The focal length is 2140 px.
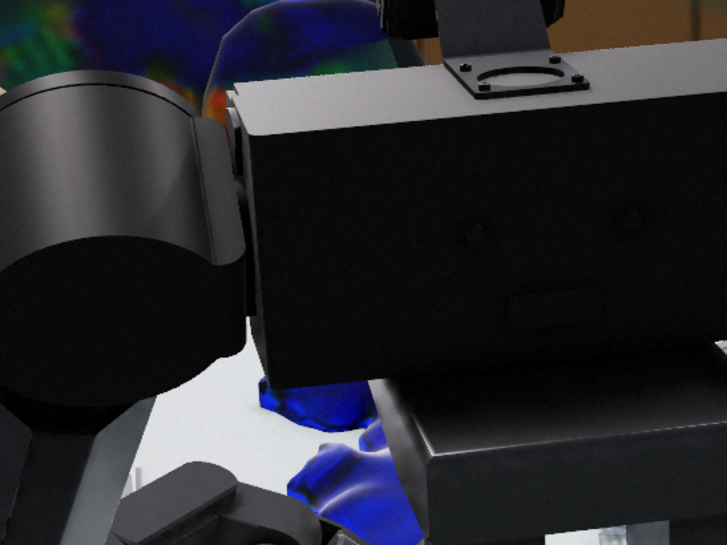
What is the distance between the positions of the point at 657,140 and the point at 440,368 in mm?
139

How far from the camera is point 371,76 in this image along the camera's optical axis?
1.012 meters

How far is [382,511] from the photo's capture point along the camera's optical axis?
1697 mm

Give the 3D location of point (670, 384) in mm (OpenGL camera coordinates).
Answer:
(133, -49, -927)

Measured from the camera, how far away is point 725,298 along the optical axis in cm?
97.0

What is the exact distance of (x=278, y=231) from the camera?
0.928m

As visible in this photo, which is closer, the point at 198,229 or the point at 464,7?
the point at 198,229

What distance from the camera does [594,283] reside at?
0.958 meters

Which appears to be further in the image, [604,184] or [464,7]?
[464,7]

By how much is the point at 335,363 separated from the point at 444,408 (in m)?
0.061

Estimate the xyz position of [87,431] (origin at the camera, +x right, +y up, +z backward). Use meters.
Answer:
(-0.130, -0.075, -1.007)

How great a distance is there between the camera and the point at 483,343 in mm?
958

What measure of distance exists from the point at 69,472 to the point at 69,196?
168mm

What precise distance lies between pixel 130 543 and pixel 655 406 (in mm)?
521

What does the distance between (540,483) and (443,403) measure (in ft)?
0.223

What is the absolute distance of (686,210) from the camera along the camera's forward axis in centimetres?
95.4

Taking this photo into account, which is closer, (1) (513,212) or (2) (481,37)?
(1) (513,212)

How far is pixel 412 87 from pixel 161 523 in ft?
1.576

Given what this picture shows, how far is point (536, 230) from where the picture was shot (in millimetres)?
946

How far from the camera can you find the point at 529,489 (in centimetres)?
87.4

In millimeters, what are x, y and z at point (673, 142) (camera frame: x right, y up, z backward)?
(136, 57, -944)
